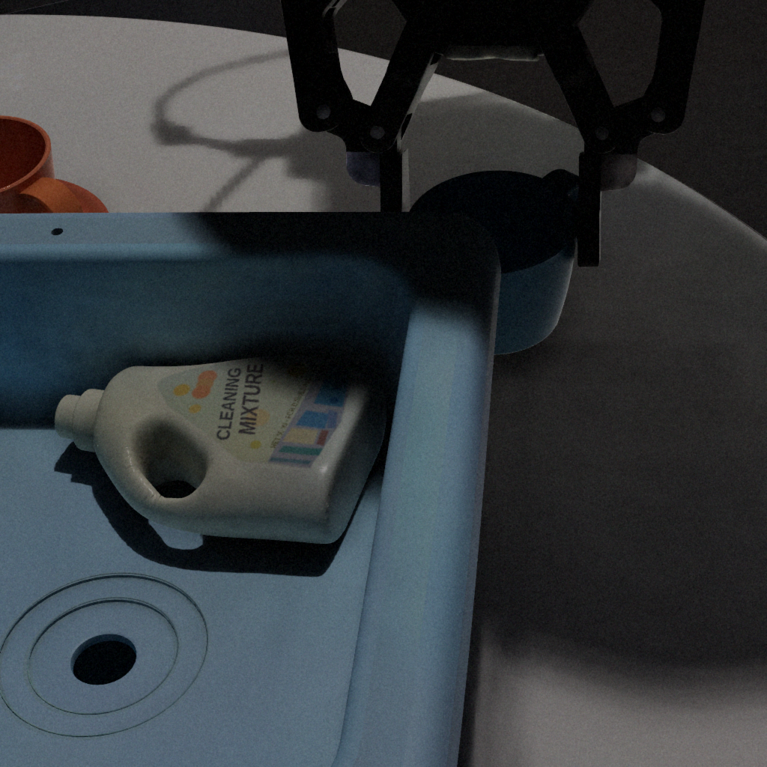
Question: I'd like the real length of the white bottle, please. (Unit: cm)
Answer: 9.9cm

